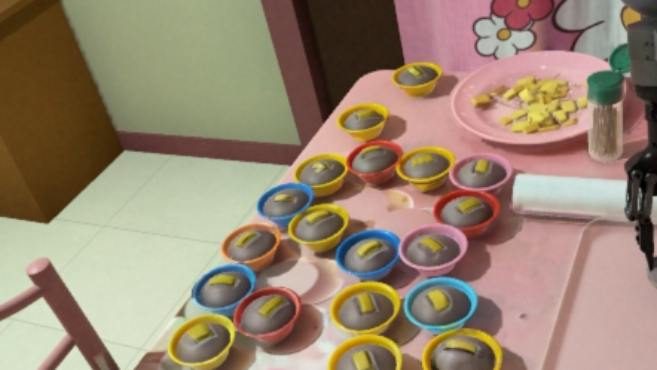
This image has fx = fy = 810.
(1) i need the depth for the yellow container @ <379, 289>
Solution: 891 millimeters.
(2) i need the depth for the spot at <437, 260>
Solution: 902 millimeters.
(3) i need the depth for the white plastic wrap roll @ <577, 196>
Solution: 917 millimeters.
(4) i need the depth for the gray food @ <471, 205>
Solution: 951 millimeters.
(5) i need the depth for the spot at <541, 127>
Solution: 1102 millimeters.
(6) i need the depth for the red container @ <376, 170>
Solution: 1067 millimeters.
